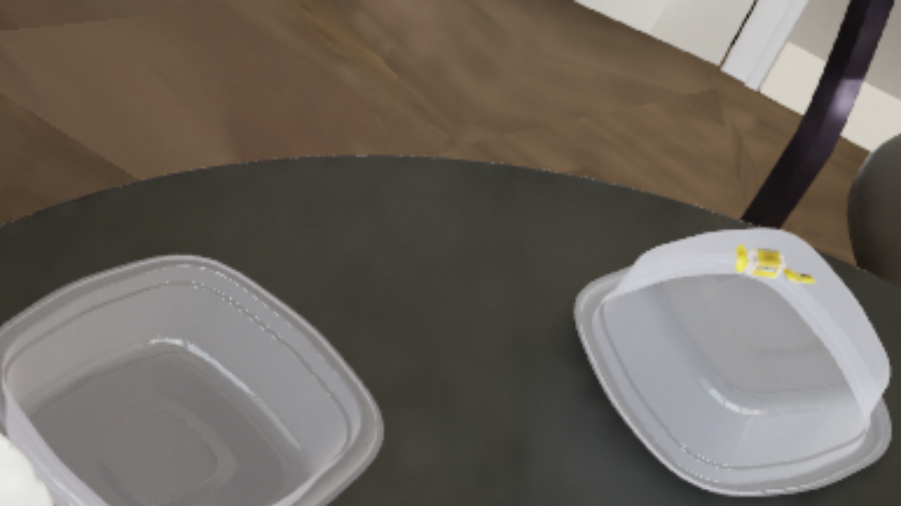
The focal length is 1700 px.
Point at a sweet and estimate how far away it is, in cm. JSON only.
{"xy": [759, 256], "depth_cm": 98.5}
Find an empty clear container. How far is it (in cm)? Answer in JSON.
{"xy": [249, 427], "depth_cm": 92.6}
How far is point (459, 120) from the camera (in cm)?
226.5
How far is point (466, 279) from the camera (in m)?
1.029
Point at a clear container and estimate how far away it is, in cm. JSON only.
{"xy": [803, 352], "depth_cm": 96.6}
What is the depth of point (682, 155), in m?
2.319
